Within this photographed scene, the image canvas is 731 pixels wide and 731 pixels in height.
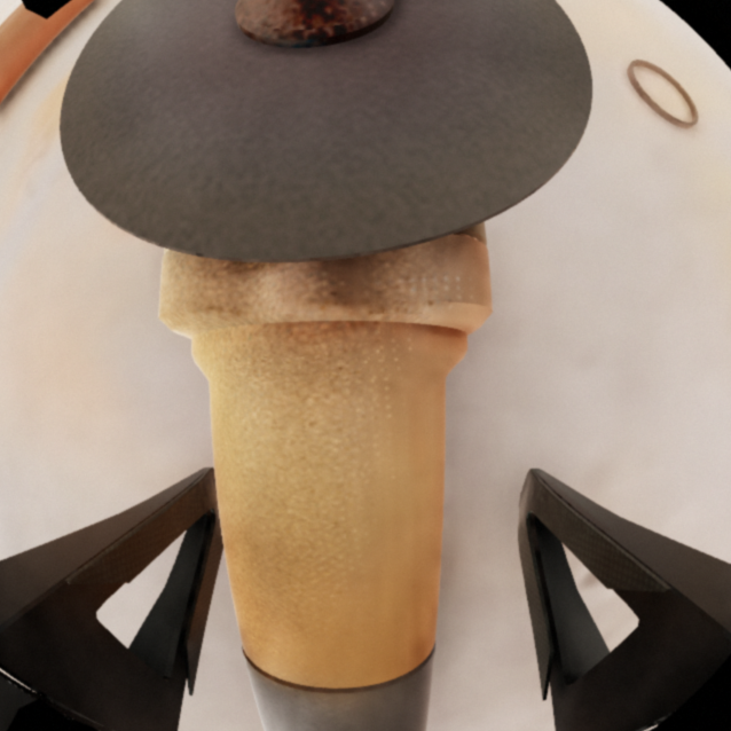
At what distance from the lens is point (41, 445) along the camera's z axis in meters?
0.13

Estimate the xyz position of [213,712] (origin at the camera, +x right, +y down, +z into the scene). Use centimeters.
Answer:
(-7.5, 17.0, 12.0)

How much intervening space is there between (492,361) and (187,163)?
11.8 centimetres

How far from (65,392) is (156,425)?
0.06 m

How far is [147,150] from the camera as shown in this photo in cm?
4.5

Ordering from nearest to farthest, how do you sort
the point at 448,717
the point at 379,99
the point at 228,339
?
the point at 379,99 < the point at 228,339 < the point at 448,717

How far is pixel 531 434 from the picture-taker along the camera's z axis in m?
0.13

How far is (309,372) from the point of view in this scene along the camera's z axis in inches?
2.47

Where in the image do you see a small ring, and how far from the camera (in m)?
(659,111), 0.142 m

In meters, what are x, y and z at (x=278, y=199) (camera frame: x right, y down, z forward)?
(-0.011, -0.021, 0.045)

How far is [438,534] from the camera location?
0.07 meters

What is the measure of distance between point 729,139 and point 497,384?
0.27 metres

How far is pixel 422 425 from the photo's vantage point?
2.74 inches

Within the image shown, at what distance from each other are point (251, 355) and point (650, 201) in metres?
0.20

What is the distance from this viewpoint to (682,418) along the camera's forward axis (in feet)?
0.42

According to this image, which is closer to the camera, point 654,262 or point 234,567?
point 234,567

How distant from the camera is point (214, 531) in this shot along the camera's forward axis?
9.1 cm

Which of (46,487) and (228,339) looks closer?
(228,339)
